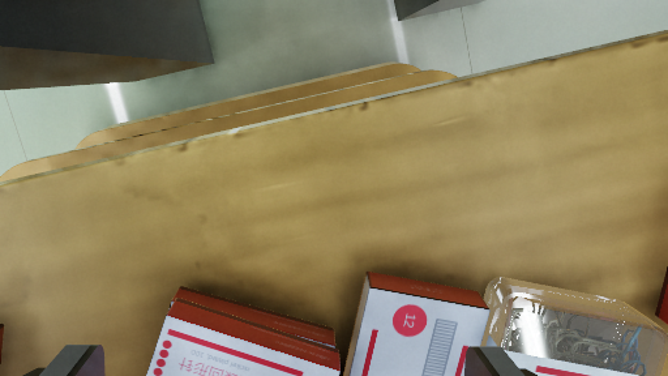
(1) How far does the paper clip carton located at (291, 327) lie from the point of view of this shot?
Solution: 20.7 centimeters
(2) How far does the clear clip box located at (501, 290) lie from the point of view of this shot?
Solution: 20.5 centimeters
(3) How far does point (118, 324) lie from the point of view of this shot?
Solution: 21.4 centimeters
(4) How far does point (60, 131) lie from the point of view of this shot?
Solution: 113.6 centimeters
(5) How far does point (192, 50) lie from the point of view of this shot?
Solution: 91.4 centimeters
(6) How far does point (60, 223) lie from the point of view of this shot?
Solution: 20.8 centimeters
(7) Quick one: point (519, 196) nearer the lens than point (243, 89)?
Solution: yes
